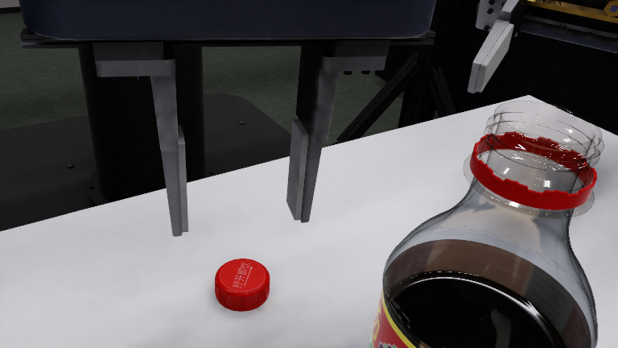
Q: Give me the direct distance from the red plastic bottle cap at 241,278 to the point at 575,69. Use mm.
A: About 1526 mm apart.
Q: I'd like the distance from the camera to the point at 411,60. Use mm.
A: It's 1726 mm away.
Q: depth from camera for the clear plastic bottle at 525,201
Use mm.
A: The camera is 125 mm from the clear plastic bottle at 525,201.
